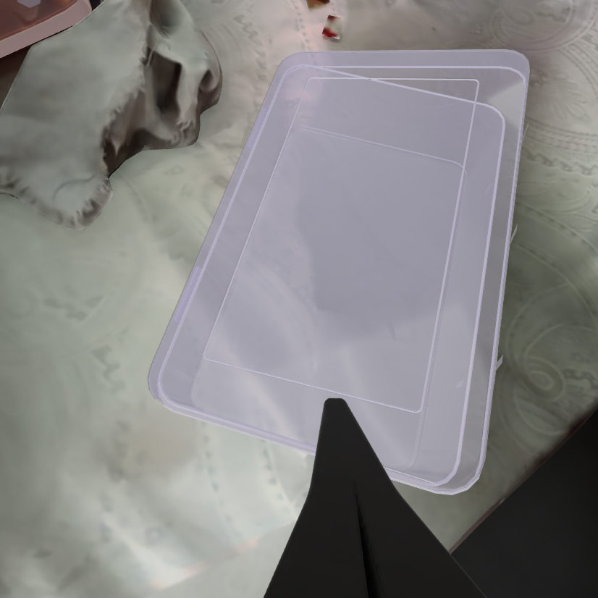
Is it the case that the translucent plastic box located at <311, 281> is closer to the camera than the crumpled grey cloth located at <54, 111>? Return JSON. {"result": true}
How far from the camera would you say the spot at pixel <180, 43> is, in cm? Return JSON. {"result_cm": 20.3}
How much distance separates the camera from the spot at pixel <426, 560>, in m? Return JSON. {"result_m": 0.063}
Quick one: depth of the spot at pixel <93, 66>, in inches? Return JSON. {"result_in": 7.3}
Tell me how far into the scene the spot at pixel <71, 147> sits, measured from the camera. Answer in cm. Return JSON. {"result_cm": 19.2}
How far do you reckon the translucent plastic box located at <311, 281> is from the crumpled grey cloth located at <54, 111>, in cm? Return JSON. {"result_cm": 15.0}
